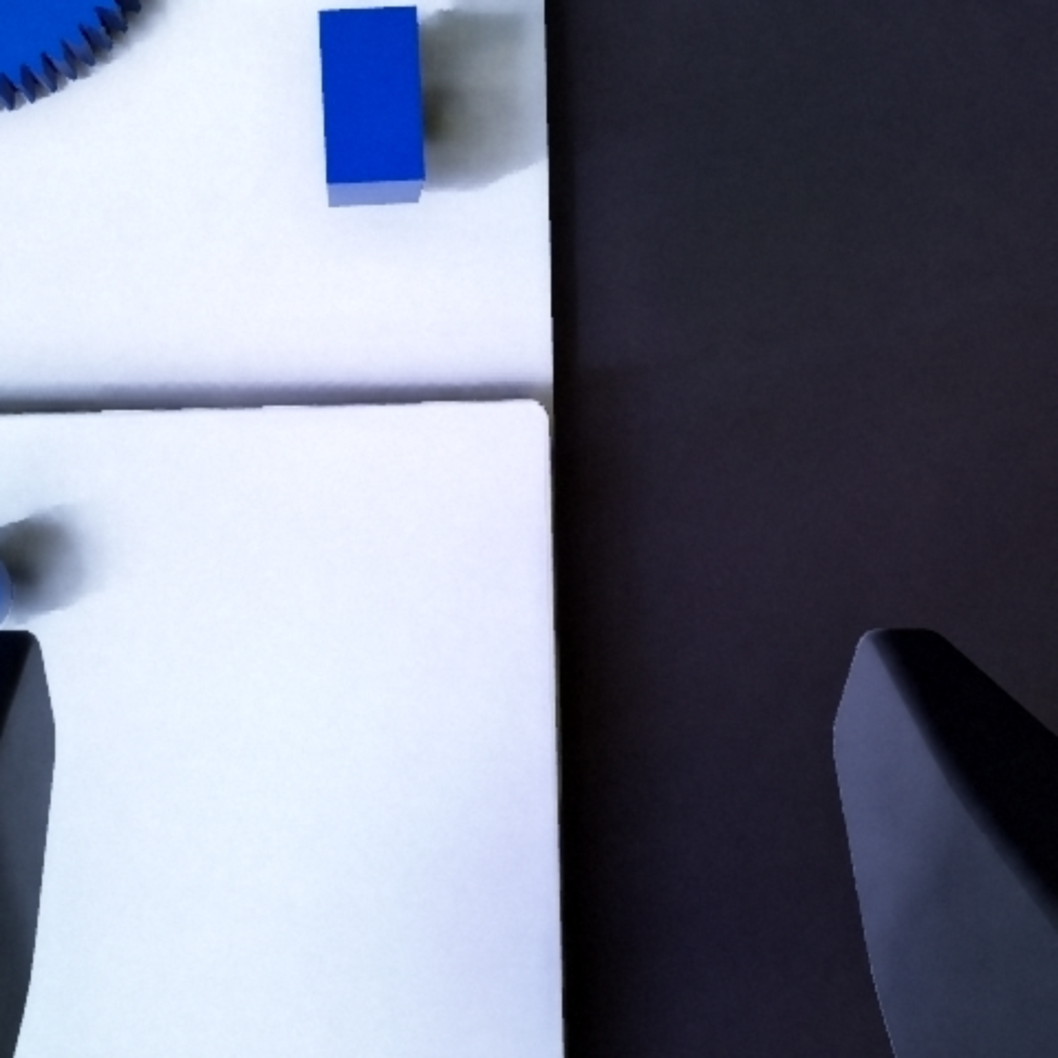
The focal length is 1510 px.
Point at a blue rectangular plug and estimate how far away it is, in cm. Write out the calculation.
Pixel: (391, 166)
Opposite edges: (367, 8), (377, 204)
Span in the image = √((377 − 367)² + (204 − 8)²) = 196 px
Real span ≈ 2.4 cm
Distance from the camera = focal length × real span / span in the image = 1510 × 2.4 / 196 = 18.5 cm
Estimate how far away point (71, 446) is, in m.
0.195
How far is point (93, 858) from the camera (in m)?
0.197
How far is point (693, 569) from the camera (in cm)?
21.6
